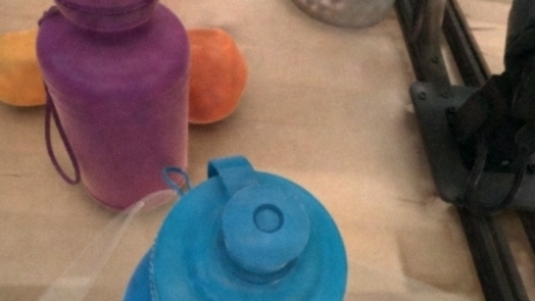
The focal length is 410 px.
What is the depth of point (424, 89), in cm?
38.0
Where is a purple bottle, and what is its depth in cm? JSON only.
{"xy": [132, 127], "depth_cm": 20.8}
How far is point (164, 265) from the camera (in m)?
0.090
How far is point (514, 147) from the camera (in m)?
0.317
